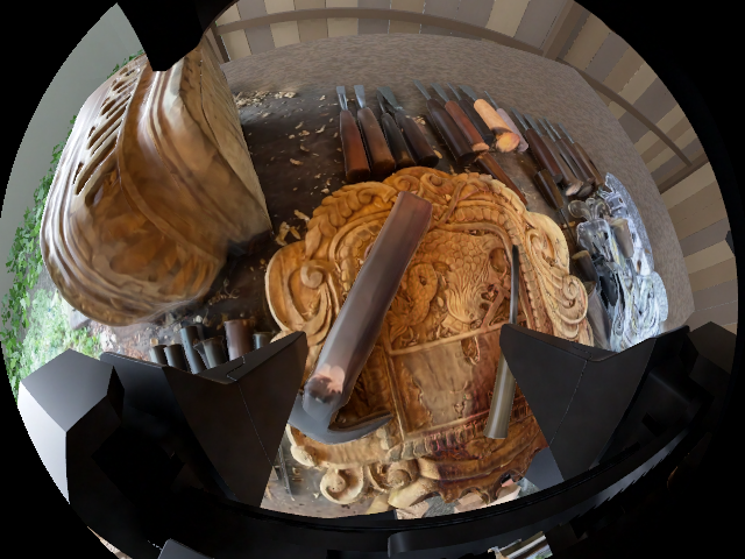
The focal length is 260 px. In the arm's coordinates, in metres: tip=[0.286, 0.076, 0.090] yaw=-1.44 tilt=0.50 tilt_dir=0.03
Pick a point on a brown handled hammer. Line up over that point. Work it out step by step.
Brown handled hammer: pixel (359, 311)
Going straight down, the gripper lands at: (383, 341)
Error right in the image ≈ -0.022 m
Error up in the image ≈ 0.027 m
Image right, in the arm's axes = (cos(yaw), sin(yaw)) = (cos(-1.44), sin(-1.44)) = (0.130, -0.991)
Image up, in the arm's axes = (-sin(yaw), cos(yaw)) = (0.991, 0.130)
Move = error right × image right + error up × image up = -0.022 × (0.130, -0.991) + 0.027 × (0.991, 0.130) = (0.024, 0.025) m
New position = tip + move = (0.286, 0.076) + (0.024, 0.025) = (0.310, 0.101) m
Length of the move = √(0.024² + 0.025²) = 0.035 m
Already lined up (within 0.02 m)? 0.035 ≥ 0.02, so no
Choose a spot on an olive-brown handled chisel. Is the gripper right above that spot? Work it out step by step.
Olive-brown handled chisel: pixel (498, 423)
Going straight down, the gripper lands at: (383, 341)
Error right in the image ≈ 0.108 m
Error up in the image ≈ -0.087 m
Image right, in the arm's axes = (cos(yaw), sin(yaw)) = (cos(-1.44), sin(-1.44)) = (0.130, -0.991)
Image up, in the arm's axes = (-sin(yaw), cos(yaw)) = (0.991, 0.130)
Move = error right × image right + error up × image up = 0.108 × (0.130, -0.991) + (-0.087) × (0.991, 0.130) = (-0.072, -0.118) m
New position = tip + move = (0.286, 0.076) + (-0.072, -0.118) = (0.214, -0.042) m
Length of the move = √((-0.072)² + (-0.118)²) = 0.138 m
Lined up (within 0.02 m)? 0.138 ≥ 0.02, so no
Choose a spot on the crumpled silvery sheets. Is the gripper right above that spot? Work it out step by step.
Crumpled silvery sheets: pixel (622, 333)
Going straight down, the gripper lands at: (383, 341)
Error right in the image ≈ 0.404 m
Error up in the image ≈ -0.028 m (measured parallel to the ground, though from here the point appears above the landing spot)
Image right, in the arm's axes = (cos(yaw), sin(yaw)) = (cos(-1.44), sin(-1.44)) = (0.130, -0.991)
Image up, in the arm's axes = (-sin(yaw), cos(yaw)) = (0.991, 0.130)
Move = error right × image right + error up × image up = 0.404 × (0.130, -0.991) + (-0.028) × (0.991, 0.130) = (0.025, -0.404) m
New position = tip + move = (0.286, 0.076) + (0.025, -0.404) = (0.311, -0.328) m
Length of the move = √(0.025² + (-0.404)²) = 0.405 m
Lined up (within 0.02 m)? 0.405 ≥ 0.02, so no
